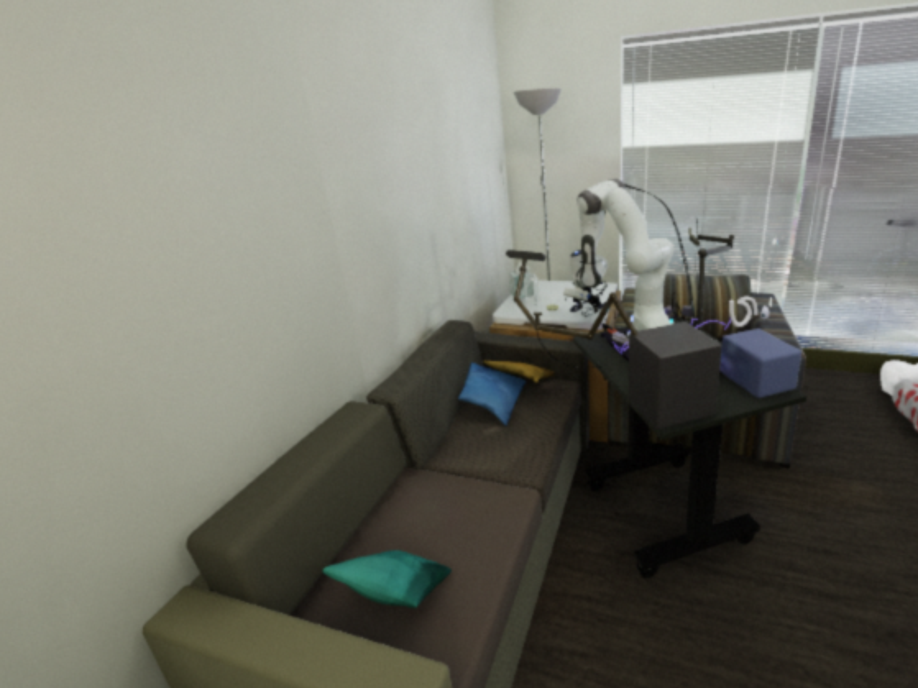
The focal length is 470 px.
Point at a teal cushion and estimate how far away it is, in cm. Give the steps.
Position in the image: (409, 590)
Edges: (336, 563), (433, 587)
Size in pixels = sqrt((433 - 336)^2 + (587 - 563)^2) = 100 px
Actual size ≈ 25.7 cm
Distance from the camera = focal length * actual size / size in pixels = 470 * 25.7 / 100 = 120.8 cm
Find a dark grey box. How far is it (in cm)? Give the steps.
Position in the image: (656, 385)
Edges: (675, 323), (675, 424)
Size in pixels = 424 - 323 = 101 px
Actual size ≈ 31.9 cm
Distance from the camera = focal length * actual size / size in pixels = 470 * 31.9 / 101 = 148.4 cm
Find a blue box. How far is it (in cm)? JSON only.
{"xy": [767, 366], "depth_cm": 150.8}
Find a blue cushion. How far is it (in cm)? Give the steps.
Position in the image: (475, 388)
Edges: (464, 381), (515, 403)
Size in pixels = sqrt((515 - 464)^2 + (403 - 381)^2) = 56 px
Actual size ≈ 24.4 cm
Distance from the camera = focal length * actual size / size in pixels = 470 * 24.4 / 56 = 204.8 cm
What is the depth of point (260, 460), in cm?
137.2
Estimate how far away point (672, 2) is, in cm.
261.2
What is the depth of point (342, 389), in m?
1.704
